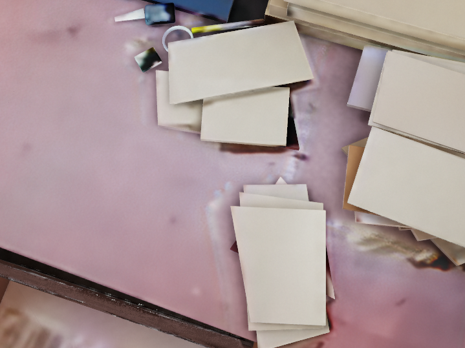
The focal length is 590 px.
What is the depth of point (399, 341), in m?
0.57
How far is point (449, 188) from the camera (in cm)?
55.7
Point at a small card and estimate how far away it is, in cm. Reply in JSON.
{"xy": [270, 44], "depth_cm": 67.4}
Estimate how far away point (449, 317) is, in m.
0.58
